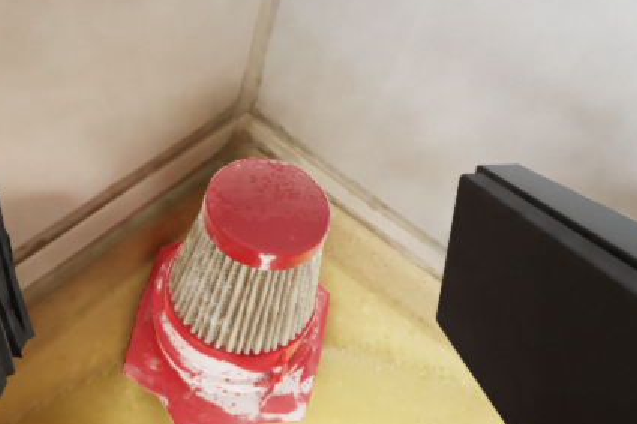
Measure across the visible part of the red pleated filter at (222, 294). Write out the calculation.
Real size ~ 9.8 cm
Opposite edges: (150, 276), (326, 322)
Apparent size = sqrt((326 - 150)**2 + (322 - 276)**2) = 182 px
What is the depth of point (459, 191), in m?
0.079
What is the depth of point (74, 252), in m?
0.246
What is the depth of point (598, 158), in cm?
19.4
